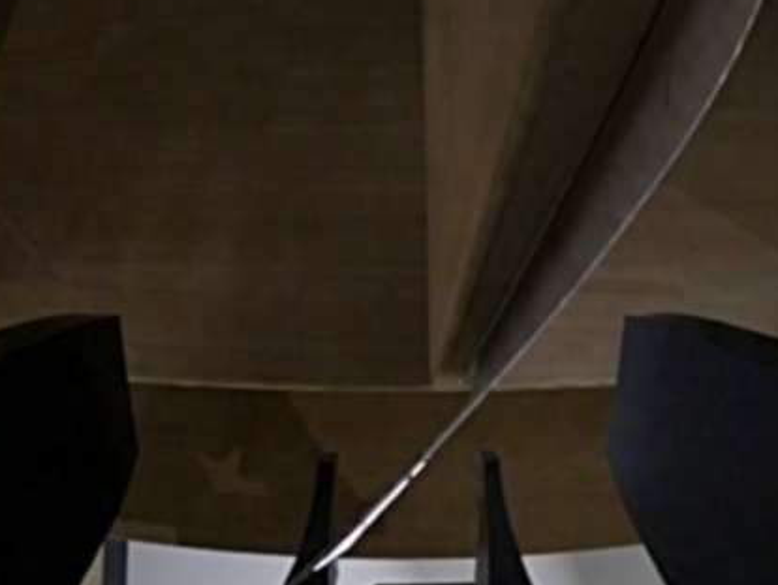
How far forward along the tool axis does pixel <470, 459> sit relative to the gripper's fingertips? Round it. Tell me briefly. 11 inches along the approach axis.
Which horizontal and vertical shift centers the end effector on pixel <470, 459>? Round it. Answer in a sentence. That's 2 inches to the right and 7 inches down.
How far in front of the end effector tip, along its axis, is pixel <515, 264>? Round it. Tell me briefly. 3 inches or so.
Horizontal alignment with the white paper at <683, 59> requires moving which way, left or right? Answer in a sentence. For the white paper, it's right.
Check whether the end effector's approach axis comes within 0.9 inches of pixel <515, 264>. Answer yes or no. No.
